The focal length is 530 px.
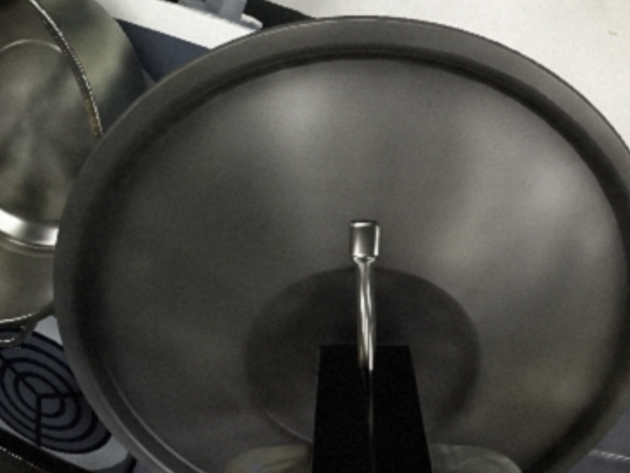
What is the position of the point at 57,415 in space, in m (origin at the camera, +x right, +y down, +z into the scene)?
(-0.142, 0.095, 0.255)

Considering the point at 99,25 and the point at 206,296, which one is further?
the point at 99,25

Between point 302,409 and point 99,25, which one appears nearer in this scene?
point 302,409

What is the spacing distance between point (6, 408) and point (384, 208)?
277 mm

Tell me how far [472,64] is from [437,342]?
0.052 metres

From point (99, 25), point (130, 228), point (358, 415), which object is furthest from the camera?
point (99, 25)

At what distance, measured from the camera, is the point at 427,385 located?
10.2 cm

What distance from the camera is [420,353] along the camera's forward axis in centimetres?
10.1

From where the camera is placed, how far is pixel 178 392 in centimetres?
10.5

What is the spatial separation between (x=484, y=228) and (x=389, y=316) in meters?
0.026

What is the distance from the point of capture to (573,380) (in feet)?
0.325

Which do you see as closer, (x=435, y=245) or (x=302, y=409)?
(x=435, y=245)

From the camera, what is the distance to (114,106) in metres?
0.144

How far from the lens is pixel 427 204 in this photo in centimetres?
8.2

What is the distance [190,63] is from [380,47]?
2.8cm

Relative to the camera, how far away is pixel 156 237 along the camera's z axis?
90mm

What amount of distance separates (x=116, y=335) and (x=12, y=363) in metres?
0.188

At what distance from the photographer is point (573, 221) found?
84mm

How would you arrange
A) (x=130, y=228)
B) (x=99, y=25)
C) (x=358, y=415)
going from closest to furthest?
1. (x=358, y=415)
2. (x=130, y=228)
3. (x=99, y=25)

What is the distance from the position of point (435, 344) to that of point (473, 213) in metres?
0.029

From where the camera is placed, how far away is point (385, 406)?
0.069 m

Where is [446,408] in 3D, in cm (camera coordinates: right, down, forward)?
(2.6, 3.4, 9.9)

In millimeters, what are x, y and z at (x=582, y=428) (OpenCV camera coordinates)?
(60, 44, 104)
